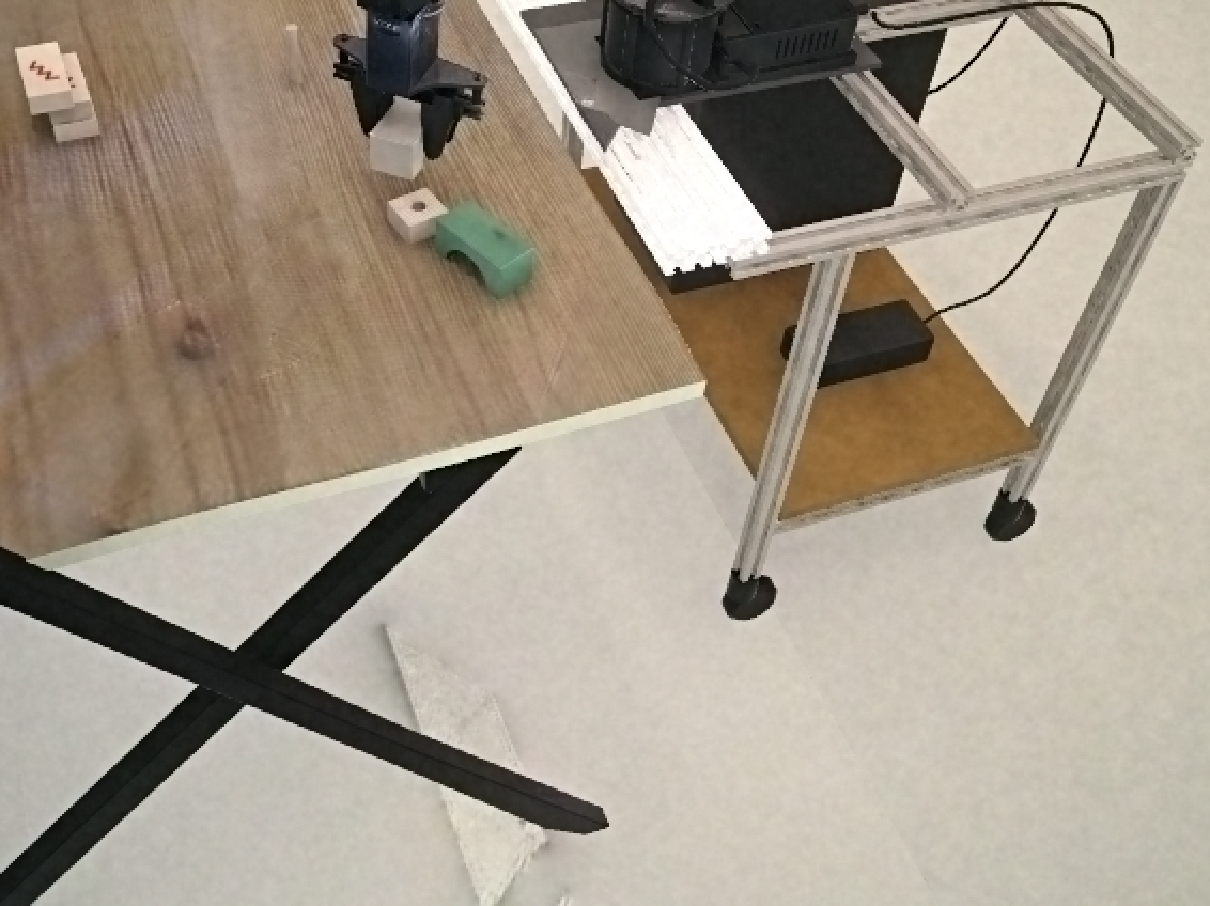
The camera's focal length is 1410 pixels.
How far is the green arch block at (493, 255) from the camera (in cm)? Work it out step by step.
Physical size ≈ 6.9 cm
Endpoints: (441, 216), (527, 281)
Size in pixels = √((527 - 441)² + (281 - 216)²) = 108 px
Depth = focal length × physical size / size in pixels = 1410 × 6.9 / 108 = 90.1 cm
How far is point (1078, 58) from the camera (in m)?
1.19
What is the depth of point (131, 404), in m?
0.82
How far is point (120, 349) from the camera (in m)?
0.85
